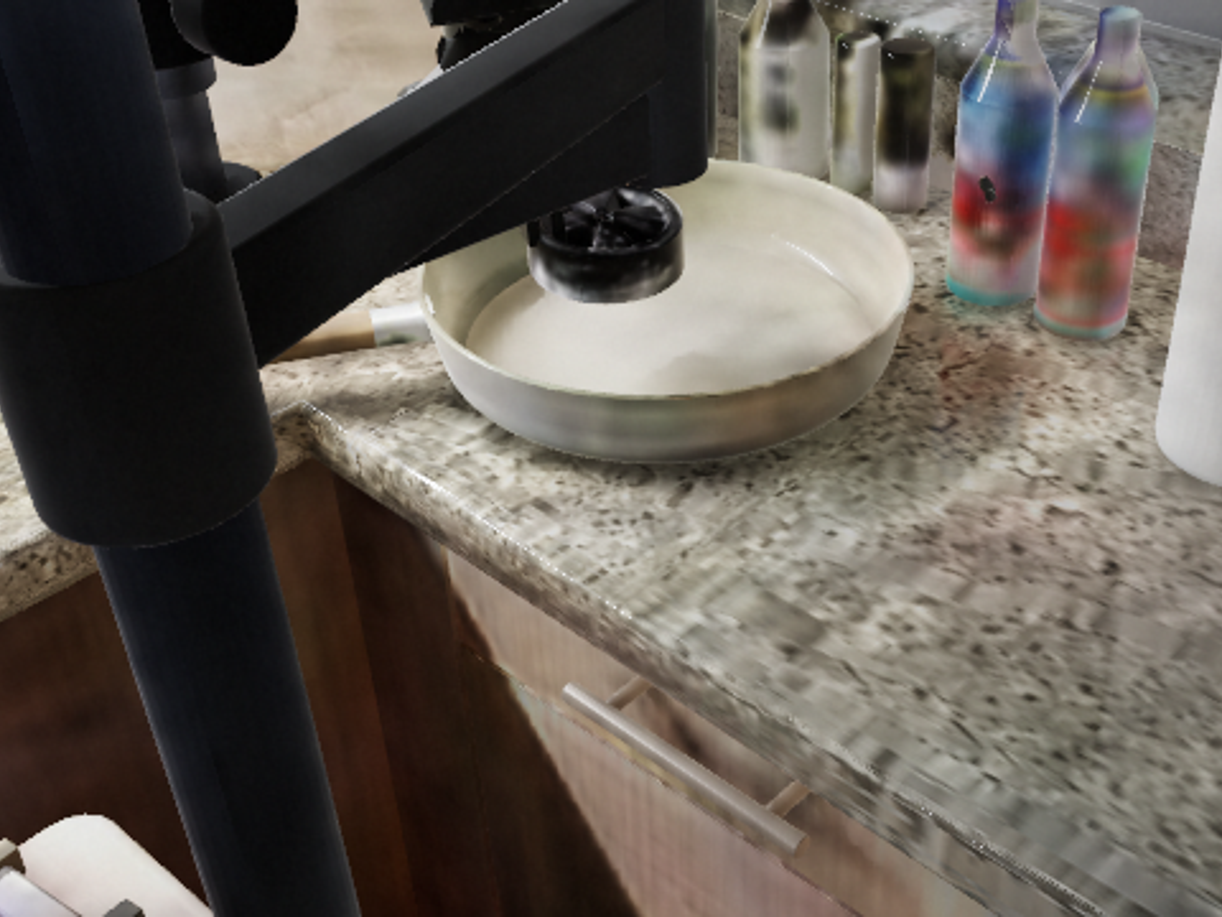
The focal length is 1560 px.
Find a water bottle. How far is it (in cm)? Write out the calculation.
Location: (1111, 105)
Endpoints: (1051, 167), (1147, 179)
Size in the image = √((1147 − 1051)² + (179 − 167)²) = 97 px
Actual size ≈ 5.4 cm
Depth = focal length × actual size / size in the image = 1560 × 5.4 / 97 = 86.8 cm
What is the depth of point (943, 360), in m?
0.928
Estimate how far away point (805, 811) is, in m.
0.780
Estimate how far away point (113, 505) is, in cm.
30.0
